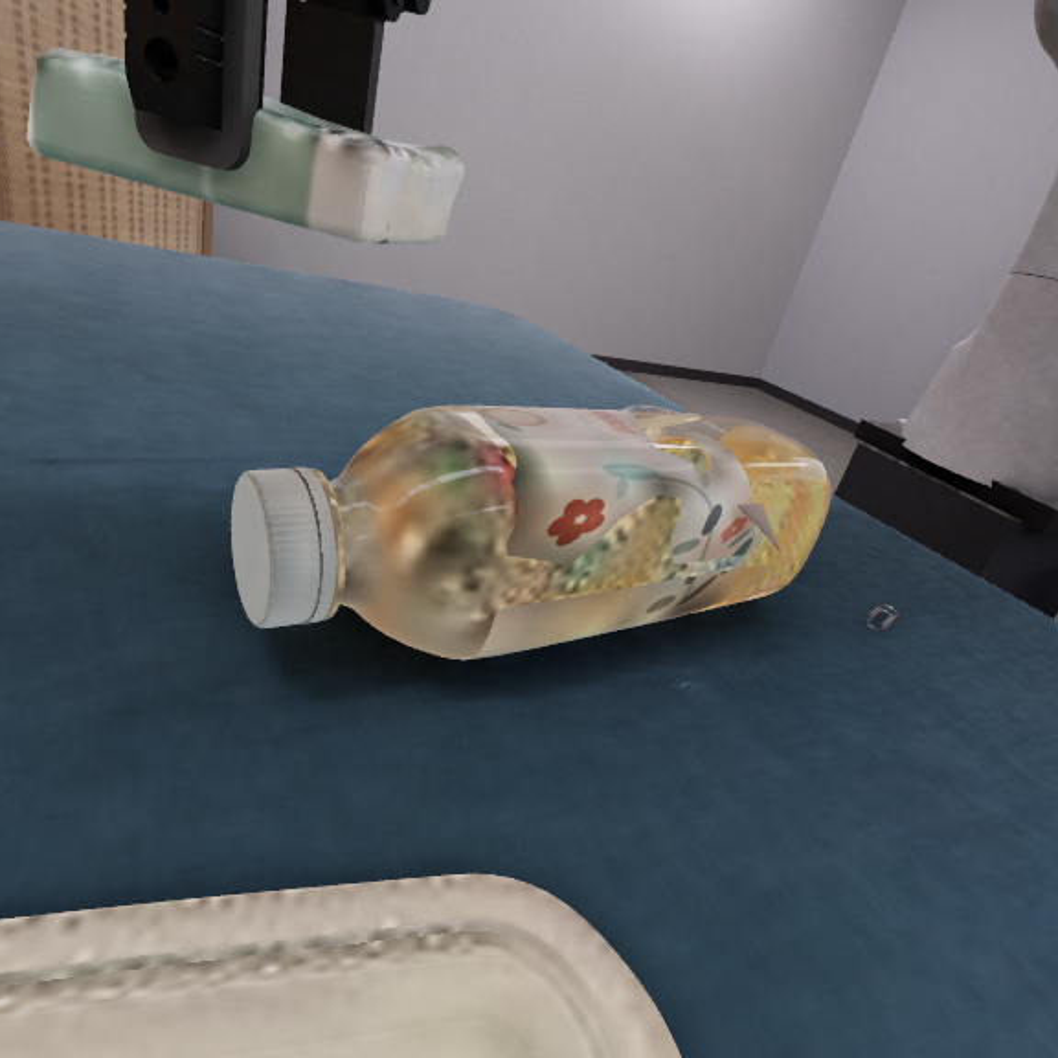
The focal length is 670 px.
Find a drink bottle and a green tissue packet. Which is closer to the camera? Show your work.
Drink bottle: at (443, 564), depth ≈ 14.9 cm
Green tissue packet: at (331, 191), depth ≈ 12.8 cm
Comparison: 12.8 < 14.9
Closer: green tissue packet
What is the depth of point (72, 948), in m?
0.093
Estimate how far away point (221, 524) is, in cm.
21.2
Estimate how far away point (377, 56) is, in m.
0.163
